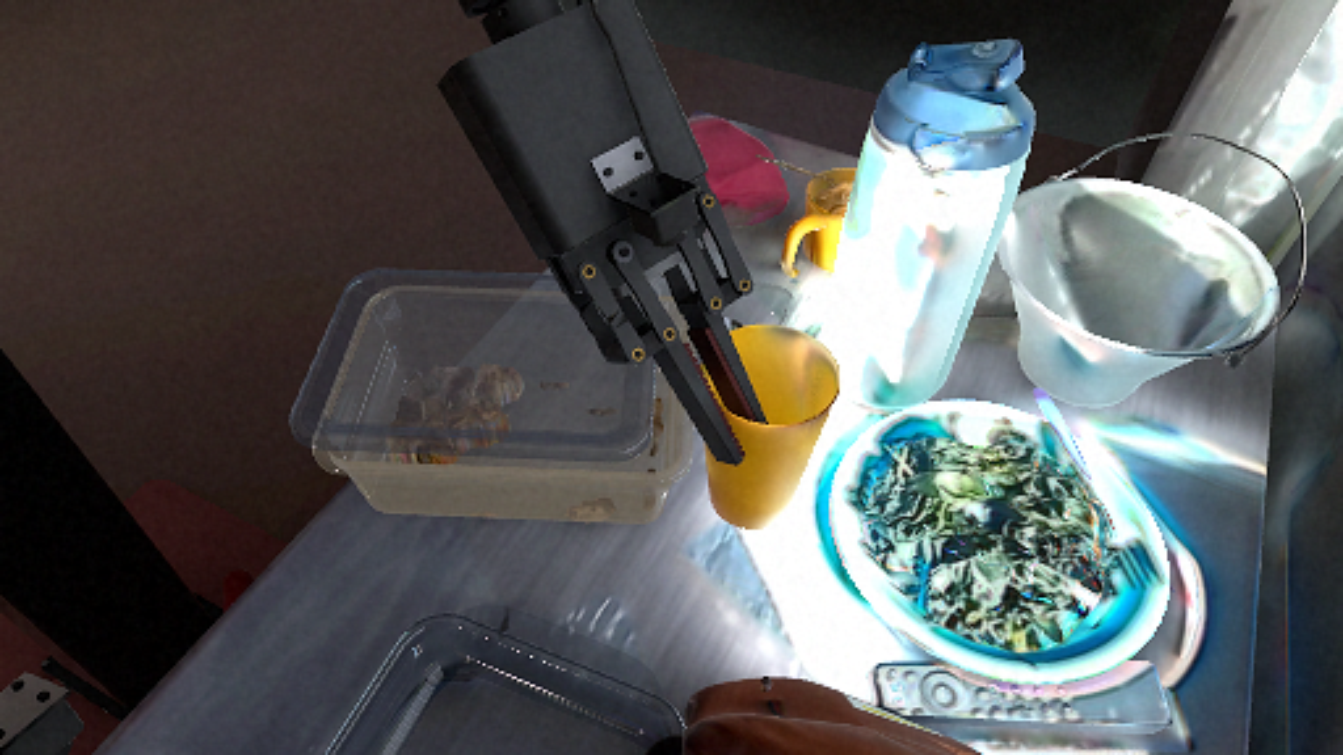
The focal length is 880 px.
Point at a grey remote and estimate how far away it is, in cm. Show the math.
Position in the image: (974, 703)
Opposite edges: (879, 697), (1163, 697)
Size in the image = 1163 - 879 = 284 px
Physical size ≈ 18.3 cm
Distance = focal length × physical size / size in the image = 880 × 18.3 / 284 = 56.7 cm
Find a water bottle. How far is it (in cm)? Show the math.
Position in the image: (887, 310)
Opposite edges: (839, 245), (980, 286)
Size in the image = √((980 - 839)² + (286 - 245)²) = 147 px
Physical size ≈ 10.7 cm
Distance = focal length × physical size / size in the image = 880 × 10.7 / 147 = 64.1 cm
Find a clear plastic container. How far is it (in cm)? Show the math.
Position in the image: (439, 326)
Opposite edges: (314, 356), (655, 371)
Size in the image = √((655 - 314)² + (371 - 356)²) = 341 px
Physical size ≈ 24.7 cm
Distance = focal length × physical size / size in the image = 880 × 24.7 / 341 = 63.7 cm
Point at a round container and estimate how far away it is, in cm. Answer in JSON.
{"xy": [1131, 294], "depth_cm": 76.9}
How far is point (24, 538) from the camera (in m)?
0.997
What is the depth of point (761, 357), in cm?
51.0
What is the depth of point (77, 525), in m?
1.054
